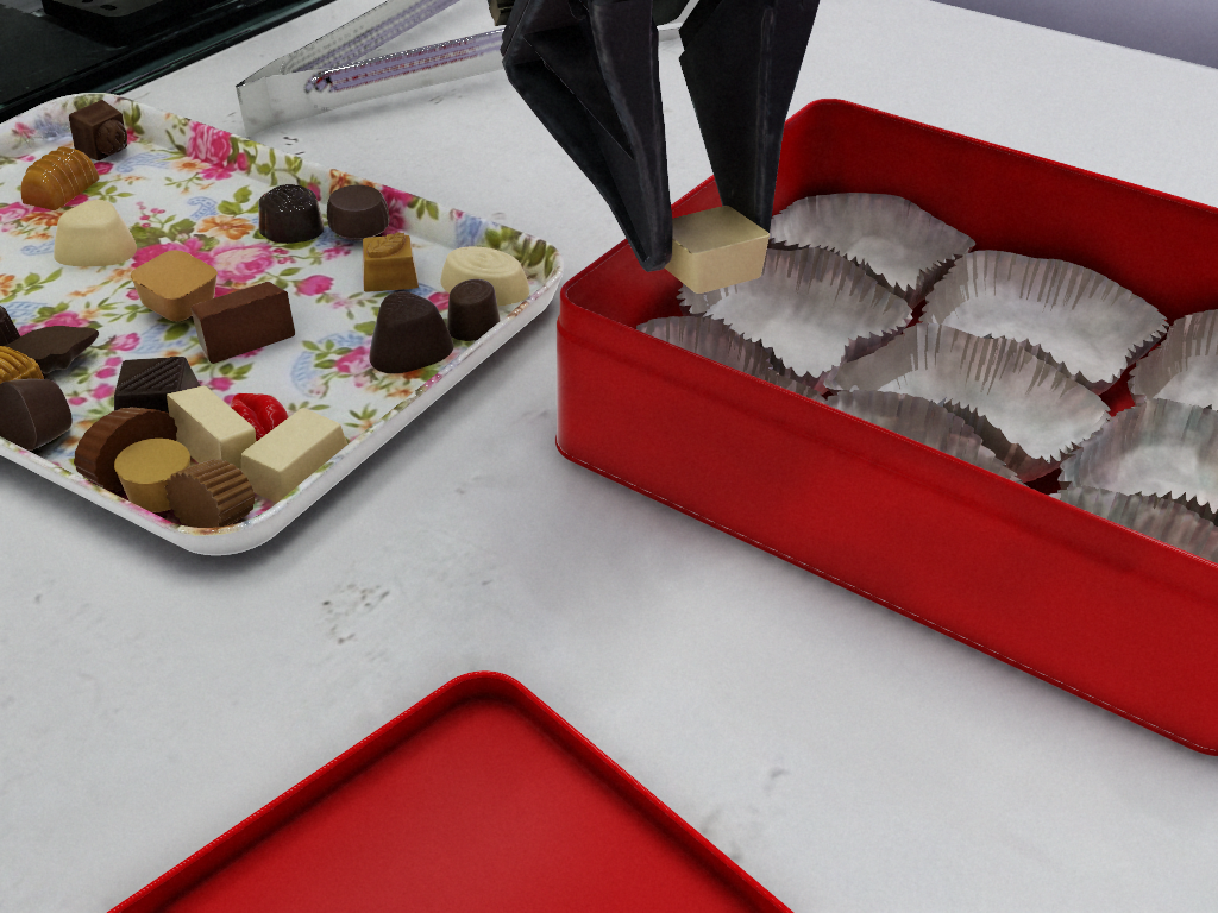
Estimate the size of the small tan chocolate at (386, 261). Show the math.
True size ≈ 2.2 cm
Endpoints: (361, 263), (415, 259)
Apparent size = √((415 − 361)² + (263 − 259)²) = 54 px
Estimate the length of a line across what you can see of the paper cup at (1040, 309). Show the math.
True size ≈ 8.3 cm
Endpoints: (948, 272), (1145, 353)
Apparent size = √((1145 − 948)² + (353 − 272)²) = 213 px
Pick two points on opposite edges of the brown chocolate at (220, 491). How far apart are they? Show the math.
True size ≈ 2.8 cm
Endpoints: (171, 508), (249, 482)
Apparent size = √((249 − 171)² + (508 − 482)²) = 82 px
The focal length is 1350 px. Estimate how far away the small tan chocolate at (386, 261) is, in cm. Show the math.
Distance = focal length × true size ÷ apparent size = 1350 × 2.2 ÷ 54 = 55.0 cm
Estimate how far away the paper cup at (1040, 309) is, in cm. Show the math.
Distance = focal length × true size ÷ apparent size = 1350 × 8.3 ÷ 213 = 52.6 cm
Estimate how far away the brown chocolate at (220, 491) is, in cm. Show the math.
Distance = focal length × true size ÷ apparent size = 1350 × 2.8 ÷ 82 = 46.1 cm
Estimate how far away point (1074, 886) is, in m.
0.354
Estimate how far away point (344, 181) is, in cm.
60.8
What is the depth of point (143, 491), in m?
0.441
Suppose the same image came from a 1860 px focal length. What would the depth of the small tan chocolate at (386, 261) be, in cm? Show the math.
Distance = focal length × true size ÷ apparent size = 1860 × 2.2 ÷ 54 = 75.8 cm
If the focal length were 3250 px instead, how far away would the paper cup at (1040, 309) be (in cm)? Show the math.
Distance = focal length × true size ÷ apparent size = 3250 × 8.3 ÷ 213 = 126.6 cm
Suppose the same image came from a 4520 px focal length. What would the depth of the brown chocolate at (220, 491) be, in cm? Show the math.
Distance = focal length × true size ÷ apparent size = 4520 × 2.8 ÷ 82 = 154.3 cm
